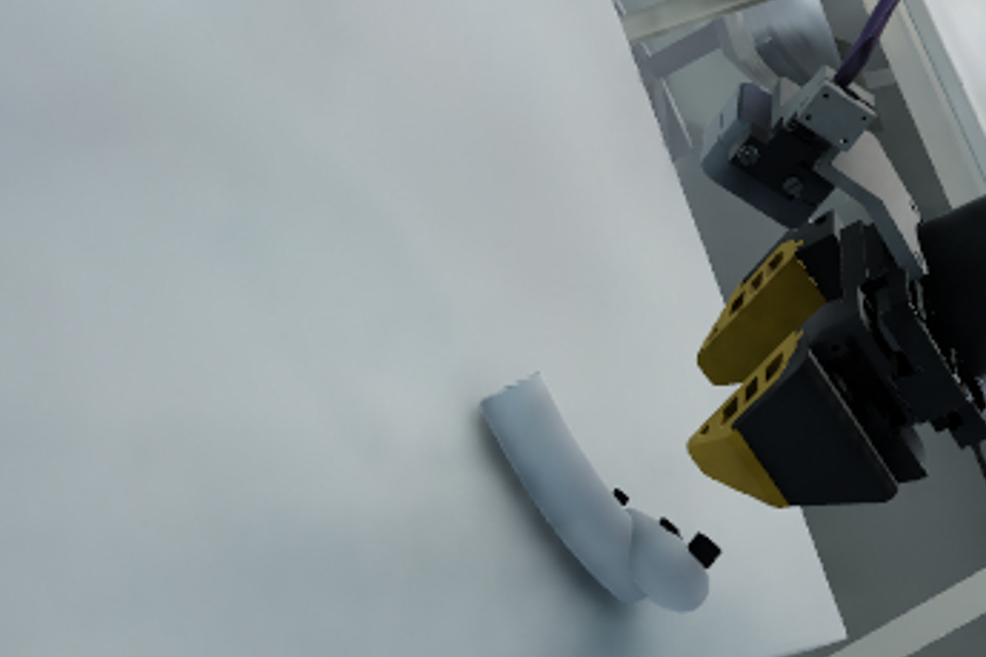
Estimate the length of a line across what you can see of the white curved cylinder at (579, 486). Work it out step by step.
Physical size: about 12.8 cm
Edge pixels: (487, 397), (702, 605)
Apparent size = sqrt((702 - 487)^2 + (605 - 397)^2) = 299 px
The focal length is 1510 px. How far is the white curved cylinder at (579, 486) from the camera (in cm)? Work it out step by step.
Depth = focal length * physical size / apparent size = 1510 * 12.8 / 299 = 64.6 cm
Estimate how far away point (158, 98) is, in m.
0.541
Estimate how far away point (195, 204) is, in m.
0.533
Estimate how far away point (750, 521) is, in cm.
83.3
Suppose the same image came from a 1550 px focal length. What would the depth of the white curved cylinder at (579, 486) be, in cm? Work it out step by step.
Depth = focal length * physical size / apparent size = 1550 * 12.8 / 299 = 66.4 cm
